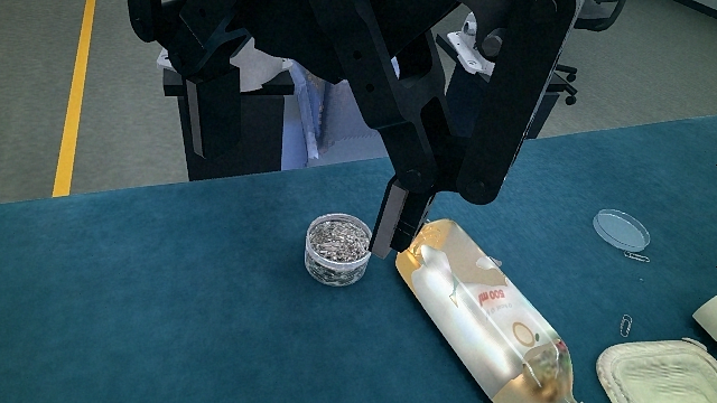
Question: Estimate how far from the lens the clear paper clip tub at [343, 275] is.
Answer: Looks like 14 inches.

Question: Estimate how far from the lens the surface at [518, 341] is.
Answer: Looks like 11 inches.

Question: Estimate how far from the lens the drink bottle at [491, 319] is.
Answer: Looks like 12 inches.

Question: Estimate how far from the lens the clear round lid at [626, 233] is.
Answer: Looks like 19 inches.

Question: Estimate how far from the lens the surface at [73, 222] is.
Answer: Looks like 15 inches.

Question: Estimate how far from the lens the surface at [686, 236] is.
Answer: Looks like 20 inches.

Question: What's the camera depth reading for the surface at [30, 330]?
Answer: Somewhere near 12 inches.

